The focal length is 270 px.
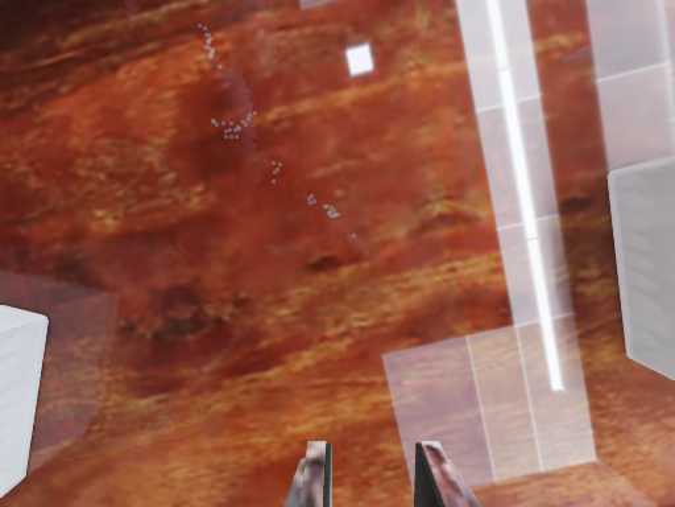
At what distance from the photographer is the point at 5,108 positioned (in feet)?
0.502

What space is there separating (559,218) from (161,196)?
0.772 feet

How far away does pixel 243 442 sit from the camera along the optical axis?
0.566ft

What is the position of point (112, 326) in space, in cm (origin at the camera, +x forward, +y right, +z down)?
(16.5, -14.0, 4.6)

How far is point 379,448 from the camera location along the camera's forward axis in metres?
0.172

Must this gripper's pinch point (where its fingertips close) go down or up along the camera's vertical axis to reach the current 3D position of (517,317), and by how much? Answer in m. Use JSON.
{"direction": "up", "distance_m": 0.022}

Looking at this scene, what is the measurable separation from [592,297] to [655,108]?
0.112m

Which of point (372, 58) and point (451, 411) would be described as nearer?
point (372, 58)

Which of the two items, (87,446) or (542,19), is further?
(87,446)

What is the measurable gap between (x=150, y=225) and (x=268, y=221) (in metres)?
0.070

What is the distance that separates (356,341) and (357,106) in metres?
0.139

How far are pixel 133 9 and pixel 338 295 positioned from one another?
197mm

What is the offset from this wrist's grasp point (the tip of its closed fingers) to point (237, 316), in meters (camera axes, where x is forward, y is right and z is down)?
(0.091, -0.071, -0.023)

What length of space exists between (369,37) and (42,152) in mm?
200

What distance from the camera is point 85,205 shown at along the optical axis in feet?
0.519

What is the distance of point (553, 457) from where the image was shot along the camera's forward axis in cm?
17.1

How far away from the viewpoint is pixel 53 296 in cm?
16.4

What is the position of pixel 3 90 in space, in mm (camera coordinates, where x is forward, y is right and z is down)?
(152, -191, -93)

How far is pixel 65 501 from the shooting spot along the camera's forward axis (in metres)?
0.178

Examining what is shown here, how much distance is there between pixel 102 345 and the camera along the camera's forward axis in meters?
0.167

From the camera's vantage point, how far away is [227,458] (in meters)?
0.174

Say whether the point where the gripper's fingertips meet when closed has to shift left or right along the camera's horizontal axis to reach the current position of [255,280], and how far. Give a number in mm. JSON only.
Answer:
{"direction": "left", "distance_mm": 60}

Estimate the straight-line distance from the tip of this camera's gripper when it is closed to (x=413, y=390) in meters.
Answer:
0.105

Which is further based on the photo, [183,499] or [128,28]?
[183,499]

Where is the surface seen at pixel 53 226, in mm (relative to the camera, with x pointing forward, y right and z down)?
(160, -171, -16)
